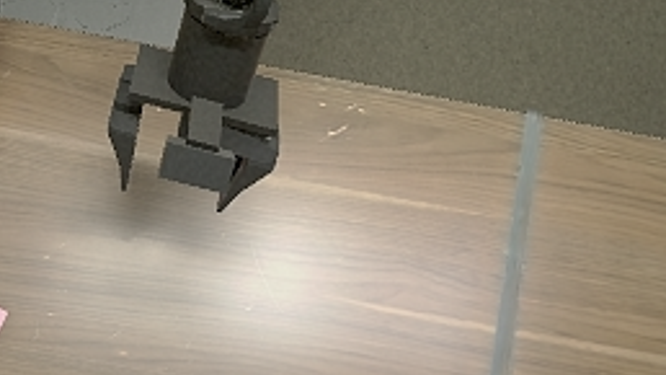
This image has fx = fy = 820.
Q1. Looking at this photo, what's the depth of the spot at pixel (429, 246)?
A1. 82.0cm

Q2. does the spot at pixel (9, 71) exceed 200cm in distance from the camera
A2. no

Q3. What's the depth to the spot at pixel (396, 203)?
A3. 82.3cm

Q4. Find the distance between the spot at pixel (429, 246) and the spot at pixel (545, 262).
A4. 11.5cm

